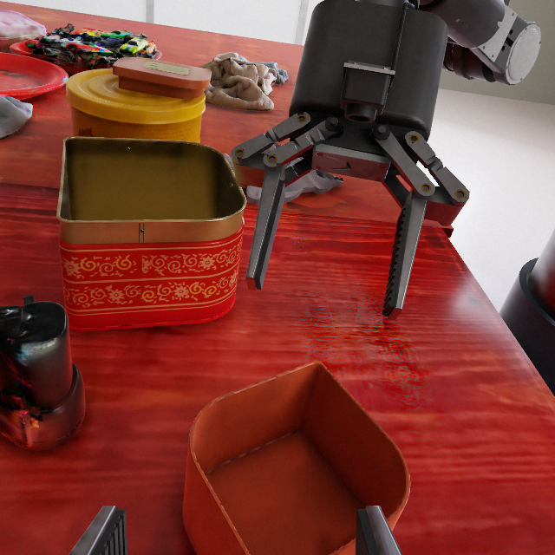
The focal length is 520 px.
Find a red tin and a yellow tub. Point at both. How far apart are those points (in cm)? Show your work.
Red tin: at (114, 193), depth ≈ 46.9 cm
Yellow tub: at (117, 102), depth ≈ 49.8 cm
Difference across the image ≈ 9.3 cm
Depth difference = 49.8 - 46.9 = 2.9 cm
Total distance = √(difference across the image² + depth difference²) = √(9.3² + 2.9²) = 9.7 cm
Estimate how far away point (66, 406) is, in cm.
28.4
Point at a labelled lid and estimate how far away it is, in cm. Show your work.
Location: (177, 84)
Edge pixels: (112, 70), (208, 85)
Apparent span = √((208 - 112)² + (85 - 70)²) = 97 px
Physical span ≈ 9.4 cm
Depth = focal length × physical span / apparent span = 520 × 9.4 / 97 = 50.4 cm
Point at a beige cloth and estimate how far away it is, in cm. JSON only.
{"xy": [220, 90], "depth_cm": 83.9}
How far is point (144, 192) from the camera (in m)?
0.476
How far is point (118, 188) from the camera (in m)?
0.467
